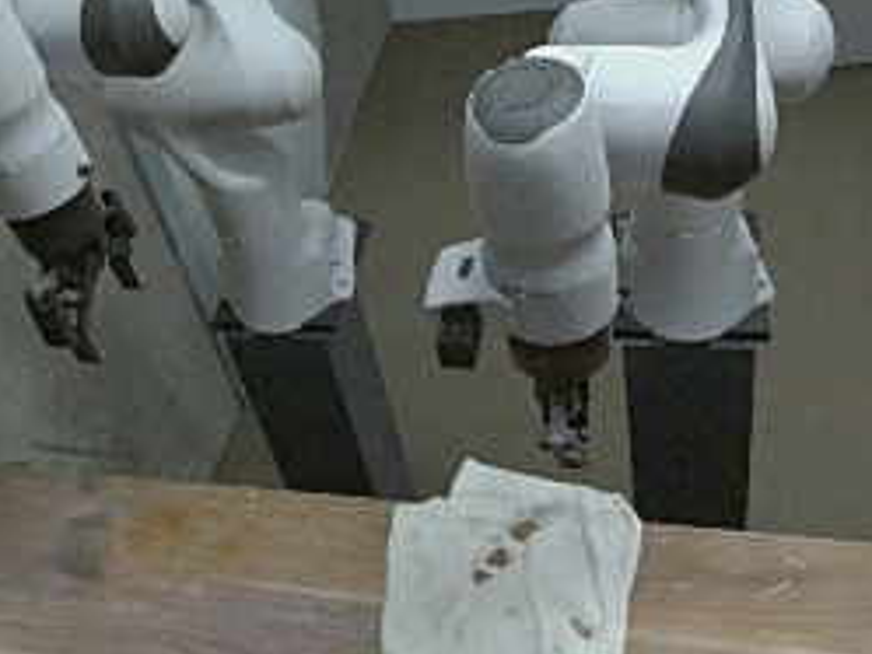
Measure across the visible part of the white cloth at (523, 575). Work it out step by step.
Real size ≈ 23.1 cm
Edges: (385, 555), (629, 591)
Apparent size = √((629 − 385)² + (591 − 555)²) = 247 px
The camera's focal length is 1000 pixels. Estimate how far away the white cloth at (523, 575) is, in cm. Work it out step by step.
Depth = focal length × real size ÷ apparent size = 1000 × 23.1 ÷ 247 = 93.5 cm
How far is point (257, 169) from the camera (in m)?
1.15
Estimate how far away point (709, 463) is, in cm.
123.0
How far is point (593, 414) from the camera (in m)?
2.12
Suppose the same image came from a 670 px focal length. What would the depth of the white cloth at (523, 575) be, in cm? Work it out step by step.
Depth = focal length × real size ÷ apparent size = 670 × 23.1 ÷ 247 = 62.7 cm
